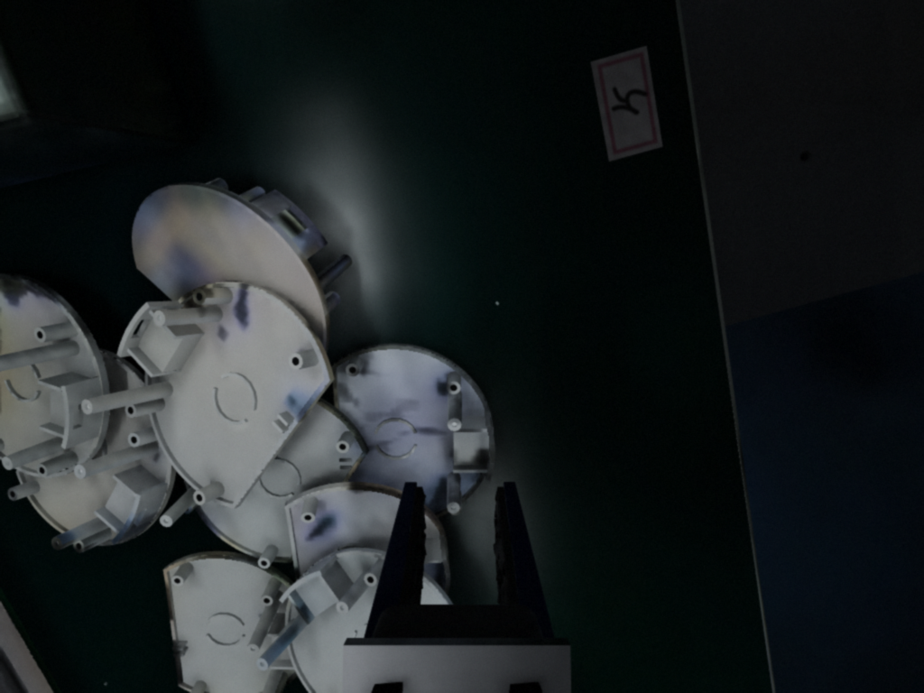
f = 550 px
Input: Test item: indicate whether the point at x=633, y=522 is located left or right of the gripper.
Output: right
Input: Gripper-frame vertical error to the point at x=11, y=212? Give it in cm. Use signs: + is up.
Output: 9.1
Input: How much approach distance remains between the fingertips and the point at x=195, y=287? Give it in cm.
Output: 5.2
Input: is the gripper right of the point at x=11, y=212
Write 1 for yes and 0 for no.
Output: 1
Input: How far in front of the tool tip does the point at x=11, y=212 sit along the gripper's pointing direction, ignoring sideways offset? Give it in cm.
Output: 6.8
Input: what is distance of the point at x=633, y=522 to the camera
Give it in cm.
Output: 25.2
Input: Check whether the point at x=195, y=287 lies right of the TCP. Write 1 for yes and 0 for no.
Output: 0
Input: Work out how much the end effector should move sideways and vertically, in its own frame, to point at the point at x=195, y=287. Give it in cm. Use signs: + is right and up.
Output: (-10.0, 6.5)
